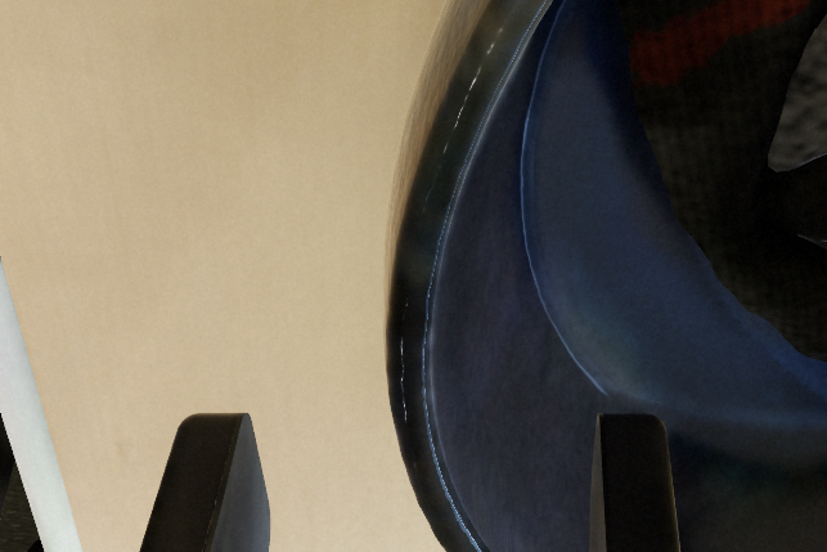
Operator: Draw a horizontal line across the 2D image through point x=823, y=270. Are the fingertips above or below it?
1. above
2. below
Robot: 2
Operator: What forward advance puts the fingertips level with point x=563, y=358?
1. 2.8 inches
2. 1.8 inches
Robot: 2
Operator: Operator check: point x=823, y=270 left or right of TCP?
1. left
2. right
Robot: 2
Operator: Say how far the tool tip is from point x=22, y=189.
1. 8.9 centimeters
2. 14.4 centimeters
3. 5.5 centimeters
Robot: 1
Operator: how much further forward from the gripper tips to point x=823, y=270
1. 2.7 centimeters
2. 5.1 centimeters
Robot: 2
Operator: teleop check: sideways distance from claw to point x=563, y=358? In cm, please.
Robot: 1.9 centimeters right.
